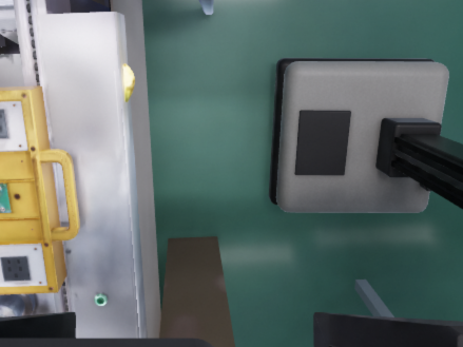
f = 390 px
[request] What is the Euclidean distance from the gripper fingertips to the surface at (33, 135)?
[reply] The surface at (33, 135) is 43.3 cm away.
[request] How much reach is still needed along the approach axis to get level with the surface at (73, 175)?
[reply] It's 39.2 cm.
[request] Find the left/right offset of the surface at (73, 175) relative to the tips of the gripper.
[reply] For the surface at (73, 175): 15.9 cm to the left.
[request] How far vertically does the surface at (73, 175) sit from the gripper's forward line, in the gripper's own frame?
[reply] That's 2.7 cm up, gripper frame.
